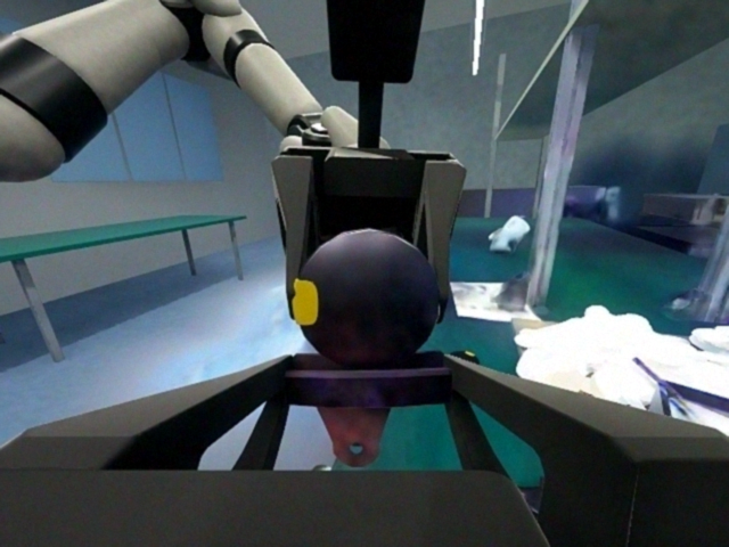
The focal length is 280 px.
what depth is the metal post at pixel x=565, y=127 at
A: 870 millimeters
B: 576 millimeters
B

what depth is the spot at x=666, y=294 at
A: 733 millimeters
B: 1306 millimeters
A

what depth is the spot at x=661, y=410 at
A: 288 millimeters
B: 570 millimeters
A

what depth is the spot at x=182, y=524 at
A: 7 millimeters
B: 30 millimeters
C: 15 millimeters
B

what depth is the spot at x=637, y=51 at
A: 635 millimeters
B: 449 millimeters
A

